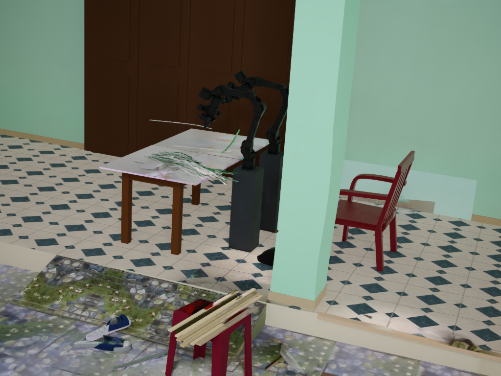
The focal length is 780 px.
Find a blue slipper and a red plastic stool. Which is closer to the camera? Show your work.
Blue slipper: at (121, 324), depth ≈ 375.6 cm
Red plastic stool: at (218, 348), depth ≈ 319.0 cm
Compare the depths: 319.0 < 375.6
Answer: red plastic stool
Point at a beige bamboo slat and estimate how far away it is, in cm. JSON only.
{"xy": [200, 313], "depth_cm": 329.0}
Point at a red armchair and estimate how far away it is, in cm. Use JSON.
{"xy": [359, 216], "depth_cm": 458.9}
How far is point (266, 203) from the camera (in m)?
4.966
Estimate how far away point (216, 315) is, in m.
3.295
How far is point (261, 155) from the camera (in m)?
4.895
